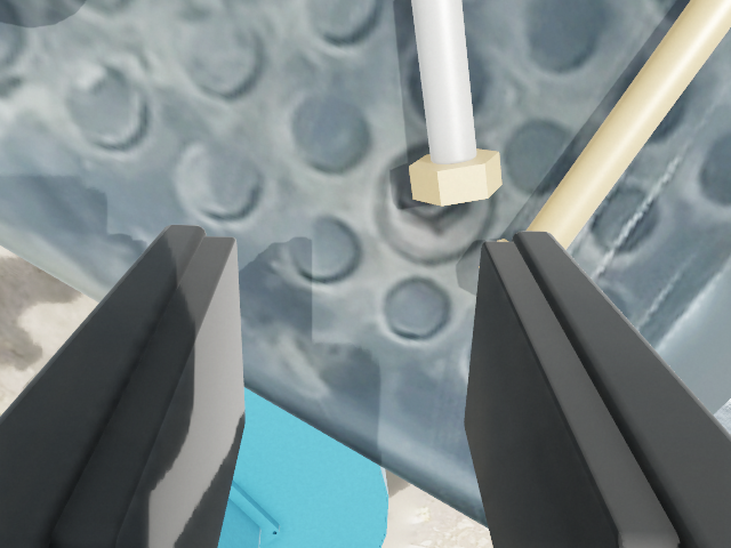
Are the gripper and the spot at pixel (635, 102) aligned to within 0.93 inches?
a) No b) Yes
-> a
I need to line up with the long brass coloured bolt near (668, 85). How far sideways?
a) right: 2.1 inches b) left: 2.1 inches
-> a
Give the along-axis distance from the fingertip plane to the long brass coloured bolt near (668, 85).
a) 2.2 inches b) 3.4 inches c) 1.4 inches
-> a
Calculate the end-effector-frame translation, excluding approach, that aligns the gripper with the bolt near (436, 24).
a) right: 0.5 inches, then up: 1.0 inches b) right: 0.5 inches, then down: 1.0 inches
-> a
Looking at this wrist-camera photo, should the end effector go up or down to be pointed right at the long brass coloured bolt near (668, 85)?
a) down b) up
-> b
Which direction and how far sideways to align the fingertips with the spot at pixel (472, 192)?
-> right: 0.8 inches
